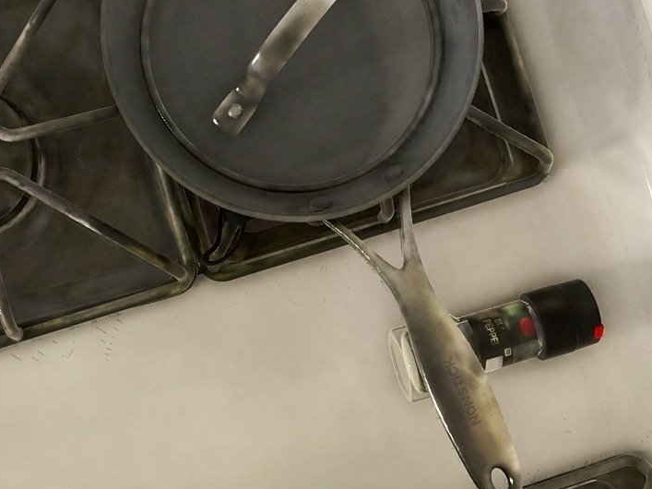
Checking: how far is the lid at (276, 77) from my camera right now in cm? Digits only. Answer: 72.5
Need depth of pixel (309, 205) from the camera. (in cm) Digits only. Answer: 72.2
Need depth of pixel (68, 183) from the camera. (in cm) Digits only. Answer: 79.7
Estimate depth: pixel (432, 325). (in cm) Digits only. Answer: 67.8
Compute the depth of pixel (116, 11) in camera coordinates. (in cm) Digits only. Answer: 71.1
For this image, is pixel (553, 410) less than 200 centimeters away from the camera? Write 1 for yes and 0 for no. Answer: 1
How far is pixel (501, 42) from the lid at (276, 77) in cm? Digits only. Answer: 16.1
how far is pixel (68, 183) from pixel (553, 410) in real life
(in cm) Digits only. Answer: 32.0
